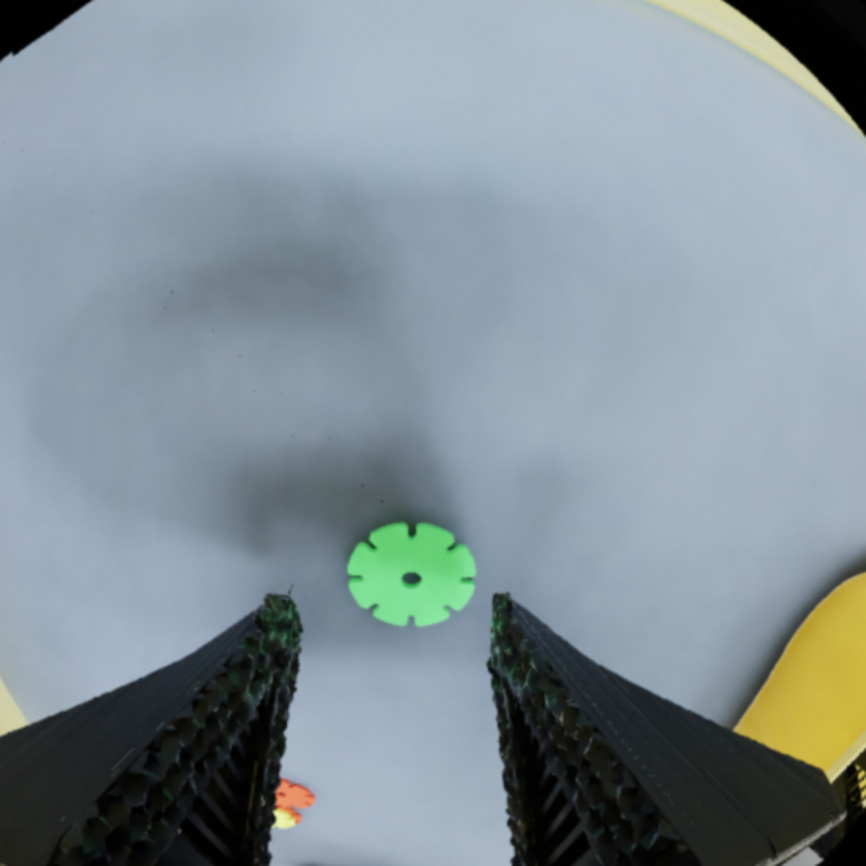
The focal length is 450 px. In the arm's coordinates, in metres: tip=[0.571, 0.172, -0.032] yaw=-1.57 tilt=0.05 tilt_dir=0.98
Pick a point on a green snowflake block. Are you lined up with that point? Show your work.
Green snowflake block: pixel (386, 565)
Going straight down, the gripper lands at: (397, 574)
Offset right in the picture ≈ -0.003 m
Offset up in the picture ≈ 0.003 m
Picture right, in the arm's axes = (cos(yaw), sin(yaw)) = (cos(-1.57), sin(-1.57)) = (0.001, -1.000)
Picture up, in the arm's axes = (-sin(yaw), cos(yaw)) = (1.000, 0.001)
Move = offset right * picture right + offset up * picture up = -0.003 * (0.001, -1.000) + 0.003 * (1.000, 0.001) = (0.003, 0.003) m
New position = tip + move = (0.571, 0.172) + (0.003, 0.003) = (0.574, 0.175) m
Distance to move = sqrt(0.003^2 + 0.003^2) = 0.004 m
Lined up (within 0.02 m)? 0.004 < 0.02, so yes
